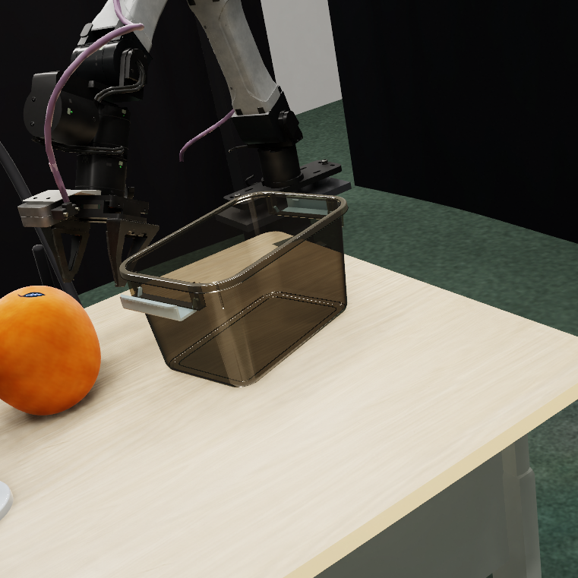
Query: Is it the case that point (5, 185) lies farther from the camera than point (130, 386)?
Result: Yes.
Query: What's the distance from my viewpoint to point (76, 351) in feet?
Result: 2.7 ft.
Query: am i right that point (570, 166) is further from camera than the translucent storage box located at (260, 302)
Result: Yes.
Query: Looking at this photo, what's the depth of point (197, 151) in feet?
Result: 9.1 ft.
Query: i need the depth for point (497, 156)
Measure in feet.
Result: 8.2 ft.
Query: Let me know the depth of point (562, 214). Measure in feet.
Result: 7.7 ft.
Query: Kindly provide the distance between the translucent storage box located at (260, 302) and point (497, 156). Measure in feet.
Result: 6.2 ft.
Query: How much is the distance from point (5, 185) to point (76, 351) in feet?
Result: 5.9 ft.
